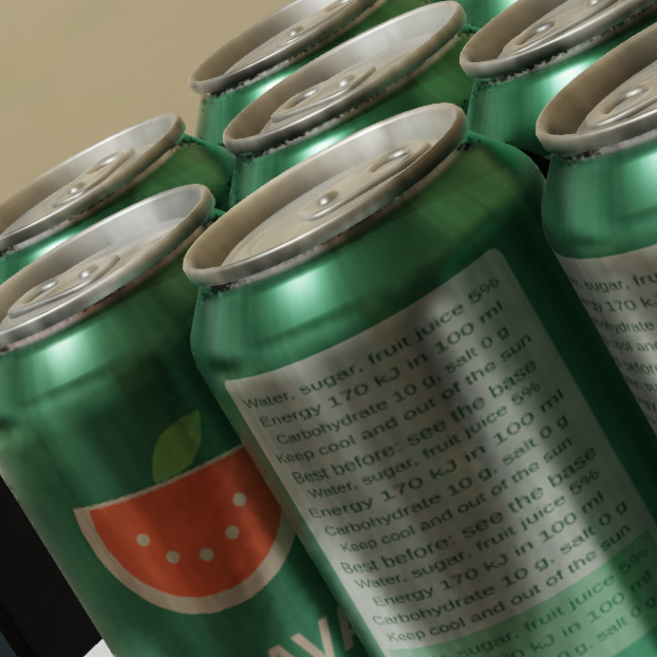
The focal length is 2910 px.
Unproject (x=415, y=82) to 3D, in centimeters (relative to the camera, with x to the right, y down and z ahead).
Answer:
(1.6, -4.6, 55.0)

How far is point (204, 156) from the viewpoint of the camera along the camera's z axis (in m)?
0.615

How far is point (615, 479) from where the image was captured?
475 millimetres

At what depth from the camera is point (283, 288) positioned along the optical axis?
18.37 inches

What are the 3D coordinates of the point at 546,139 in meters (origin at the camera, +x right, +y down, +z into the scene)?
(0.033, -0.028, 0.436)

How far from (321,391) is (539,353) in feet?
0.117

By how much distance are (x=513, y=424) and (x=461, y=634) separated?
37 millimetres

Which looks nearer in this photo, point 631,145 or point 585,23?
point 631,145

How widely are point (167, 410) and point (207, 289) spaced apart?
0.036 meters

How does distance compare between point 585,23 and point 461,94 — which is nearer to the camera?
point 585,23

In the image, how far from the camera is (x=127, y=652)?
0.538 m

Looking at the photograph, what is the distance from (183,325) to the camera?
511 mm

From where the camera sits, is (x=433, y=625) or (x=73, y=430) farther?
(x=73, y=430)

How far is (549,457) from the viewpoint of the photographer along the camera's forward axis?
469 mm

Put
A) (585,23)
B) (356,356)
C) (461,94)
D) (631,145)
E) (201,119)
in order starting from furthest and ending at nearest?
(201,119)
(461,94)
(585,23)
(356,356)
(631,145)

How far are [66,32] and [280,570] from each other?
0.849m

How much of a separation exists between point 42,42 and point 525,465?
916mm

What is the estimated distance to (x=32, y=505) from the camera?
0.531m

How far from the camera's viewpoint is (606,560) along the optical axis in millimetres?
474

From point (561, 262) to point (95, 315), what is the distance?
104mm

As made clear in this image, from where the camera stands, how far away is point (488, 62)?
0.506 metres

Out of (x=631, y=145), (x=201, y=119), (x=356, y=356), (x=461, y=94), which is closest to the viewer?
(x=631, y=145)

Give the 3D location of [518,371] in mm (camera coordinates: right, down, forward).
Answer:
(30, 7, 467)
